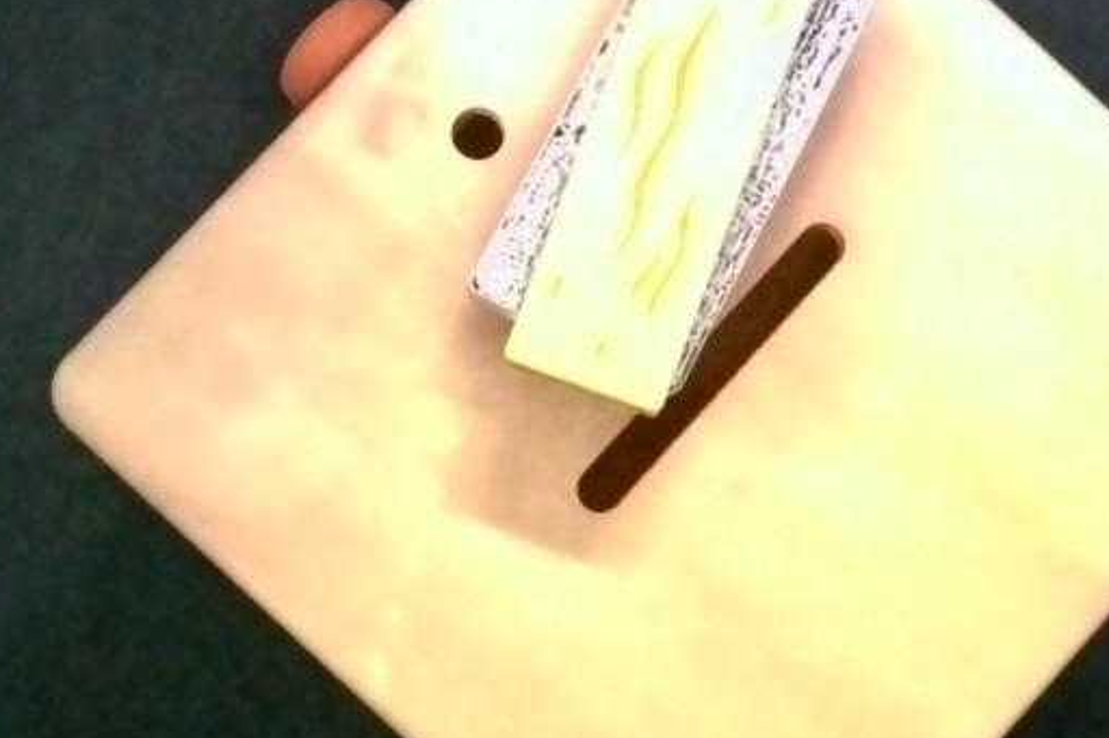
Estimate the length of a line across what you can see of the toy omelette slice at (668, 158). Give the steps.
Actual size: about 2.5 cm
Edge pixels: (587, 128), (744, 186)
Size in the image = sqrt((744 - 587)^2 + (186 - 128)^2) = 167 px
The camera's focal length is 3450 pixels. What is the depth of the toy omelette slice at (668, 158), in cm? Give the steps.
Depth = focal length * actual size / size in the image = 3450 * 2.5 / 167 = 51.6 cm
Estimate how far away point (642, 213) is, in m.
0.518
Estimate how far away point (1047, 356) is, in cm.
55.9
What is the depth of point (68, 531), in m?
0.641
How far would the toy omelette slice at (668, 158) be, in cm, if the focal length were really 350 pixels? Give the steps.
Depth = focal length * actual size / size in the image = 350 * 2.5 / 167 = 5.2 cm
